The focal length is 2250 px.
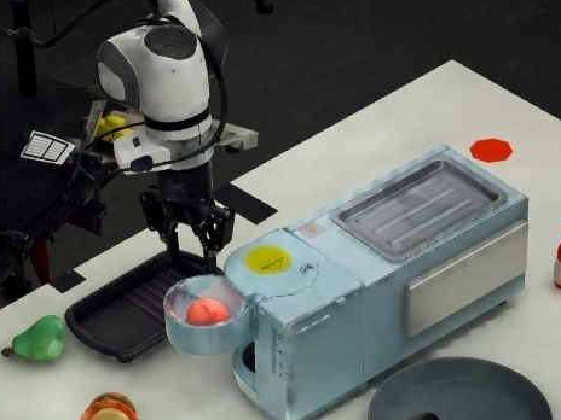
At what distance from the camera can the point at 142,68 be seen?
290.3 centimetres

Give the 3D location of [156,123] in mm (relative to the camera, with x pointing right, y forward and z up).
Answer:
(-162, 2927, 113)

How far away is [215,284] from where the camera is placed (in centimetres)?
312.5

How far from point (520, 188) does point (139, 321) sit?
26.52 inches

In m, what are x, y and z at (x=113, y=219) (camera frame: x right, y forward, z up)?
(-0.357, 4.779, -0.019)

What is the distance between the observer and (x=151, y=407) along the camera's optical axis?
319.5 centimetres

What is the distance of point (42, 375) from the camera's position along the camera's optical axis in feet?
10.662

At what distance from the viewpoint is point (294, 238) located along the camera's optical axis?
316.4 centimetres

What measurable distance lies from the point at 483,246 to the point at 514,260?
0.081 metres

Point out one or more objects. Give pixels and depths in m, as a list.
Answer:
- light blue machine [287, 286]: 3.079 m
- green pear [52, 342]: 3.231 m

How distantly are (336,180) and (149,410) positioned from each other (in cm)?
60.6

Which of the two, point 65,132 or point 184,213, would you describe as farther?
point 65,132

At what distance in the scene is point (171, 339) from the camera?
308.6cm

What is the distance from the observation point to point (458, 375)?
3230 millimetres

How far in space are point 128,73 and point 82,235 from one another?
6.027ft

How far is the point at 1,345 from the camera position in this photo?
330.3 cm

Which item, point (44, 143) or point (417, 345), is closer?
point (417, 345)
